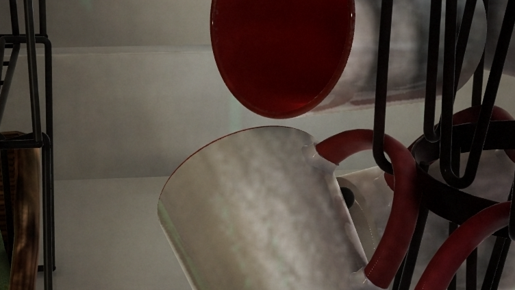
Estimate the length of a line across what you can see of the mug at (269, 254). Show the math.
True size ≈ 11.1 cm
Edges: (175, 254), (405, 254)
Size in pixels = 405 - 175 = 230 px
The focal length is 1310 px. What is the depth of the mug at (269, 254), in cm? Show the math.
Depth = focal length · true size / size in pixels = 1310 · 11.1 / 230 = 63.2 cm
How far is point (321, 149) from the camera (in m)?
0.617
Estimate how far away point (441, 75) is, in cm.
63.0
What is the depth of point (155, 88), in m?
1.046
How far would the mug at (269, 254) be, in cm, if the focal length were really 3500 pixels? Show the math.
Depth = focal length · true size / size in pixels = 3500 · 11.1 / 230 = 168.9 cm
